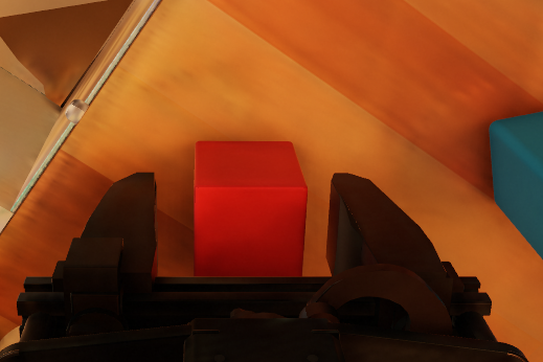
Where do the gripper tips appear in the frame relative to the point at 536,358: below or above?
above

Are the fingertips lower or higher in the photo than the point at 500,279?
higher

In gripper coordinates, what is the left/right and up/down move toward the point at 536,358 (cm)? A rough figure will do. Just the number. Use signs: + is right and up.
[10, -6]

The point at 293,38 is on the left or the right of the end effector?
right

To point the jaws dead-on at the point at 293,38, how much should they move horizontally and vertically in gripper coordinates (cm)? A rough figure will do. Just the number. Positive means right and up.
[1, 4]

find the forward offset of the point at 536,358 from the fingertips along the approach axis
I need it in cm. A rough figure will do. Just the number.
2

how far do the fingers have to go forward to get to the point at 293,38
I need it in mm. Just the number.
17

